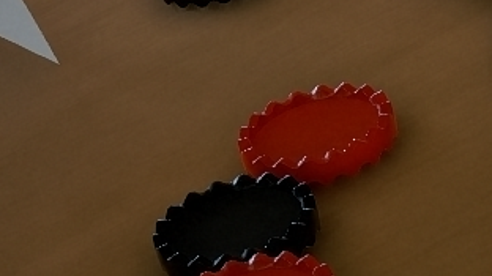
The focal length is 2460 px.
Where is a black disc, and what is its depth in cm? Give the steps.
Position in the image: (272, 223)
Edge pixels: (154, 246), (316, 203)
Size in the image = sqrt((316 - 154)**2 + (246 - 203)**2) = 168 px
Physical size ~ 3.2 cm
Depth = focal length * physical size / size in the image = 2460 * 3.2 / 168 = 46.9 cm
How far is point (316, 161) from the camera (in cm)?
48.5
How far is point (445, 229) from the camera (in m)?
0.462
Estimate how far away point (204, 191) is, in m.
0.497
